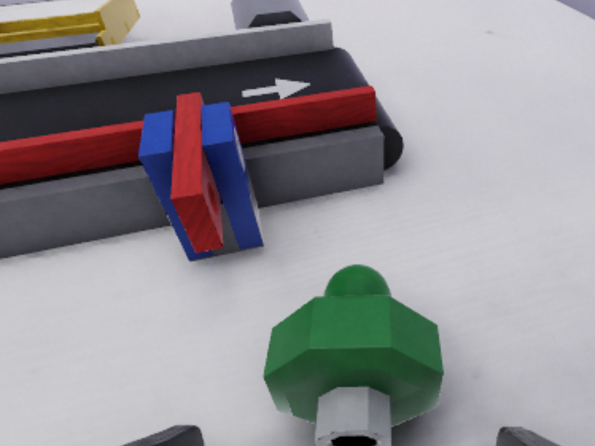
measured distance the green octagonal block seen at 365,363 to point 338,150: 13.1 centimeters
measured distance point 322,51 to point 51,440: 25.4 centimeters
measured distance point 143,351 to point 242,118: 11.0 centimeters
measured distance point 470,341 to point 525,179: 11.2 centimeters
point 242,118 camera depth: 21.4 centimeters
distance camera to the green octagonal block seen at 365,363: 10.8 centimeters
